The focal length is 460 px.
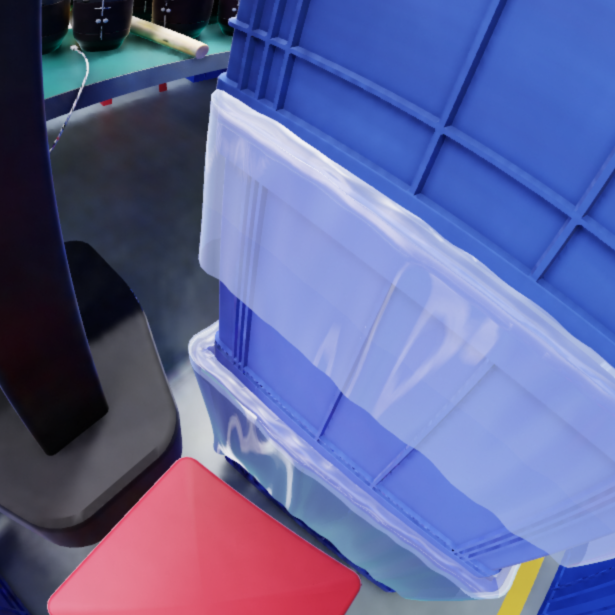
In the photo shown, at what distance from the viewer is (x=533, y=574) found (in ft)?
3.10

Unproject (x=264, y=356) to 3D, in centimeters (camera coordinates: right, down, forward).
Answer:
(-6.0, 6.8, 63.3)

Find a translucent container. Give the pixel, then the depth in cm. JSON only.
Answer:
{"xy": [350, 256], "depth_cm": 38.6}

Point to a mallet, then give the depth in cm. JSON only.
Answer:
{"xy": [194, 48], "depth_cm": 70.1}

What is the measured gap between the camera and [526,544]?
45.3cm

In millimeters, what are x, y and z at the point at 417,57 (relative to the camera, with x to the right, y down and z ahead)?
(74, -178, 285)

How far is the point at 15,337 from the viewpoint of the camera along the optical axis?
0.49 meters

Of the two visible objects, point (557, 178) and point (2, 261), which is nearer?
point (557, 178)

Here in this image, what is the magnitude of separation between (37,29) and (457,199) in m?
0.38

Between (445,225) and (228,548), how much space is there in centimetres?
44.4

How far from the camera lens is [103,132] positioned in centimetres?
184.3

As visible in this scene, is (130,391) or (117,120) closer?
(130,391)

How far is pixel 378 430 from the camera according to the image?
534 millimetres

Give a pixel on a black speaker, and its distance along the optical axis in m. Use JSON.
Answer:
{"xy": [99, 1], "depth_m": 0.600}

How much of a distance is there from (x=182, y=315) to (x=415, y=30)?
1.13m

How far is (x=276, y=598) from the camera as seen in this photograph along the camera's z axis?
47.1 cm

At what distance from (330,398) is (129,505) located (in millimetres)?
458

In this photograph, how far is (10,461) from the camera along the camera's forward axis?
65.5cm

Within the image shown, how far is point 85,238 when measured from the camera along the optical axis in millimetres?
1409

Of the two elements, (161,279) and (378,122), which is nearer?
(378,122)
